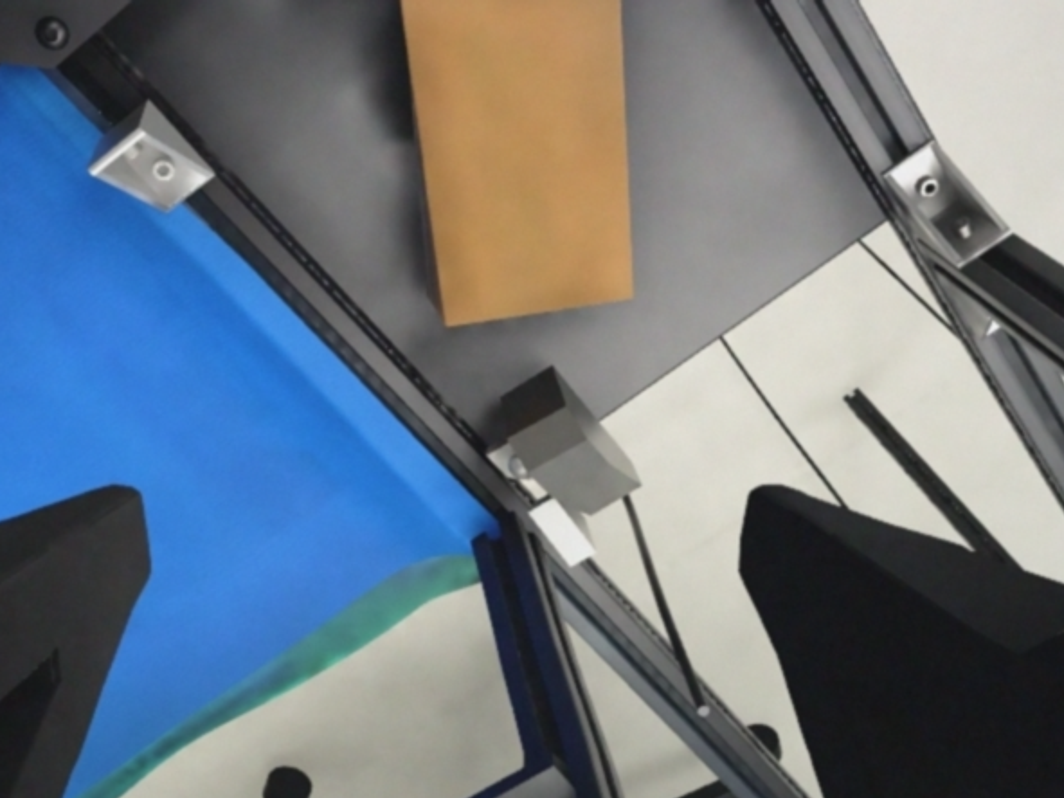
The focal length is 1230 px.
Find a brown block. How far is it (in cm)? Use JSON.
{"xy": [483, 87], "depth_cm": 35.8}
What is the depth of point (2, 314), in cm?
40.2
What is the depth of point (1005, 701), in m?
0.084
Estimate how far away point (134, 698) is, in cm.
48.7
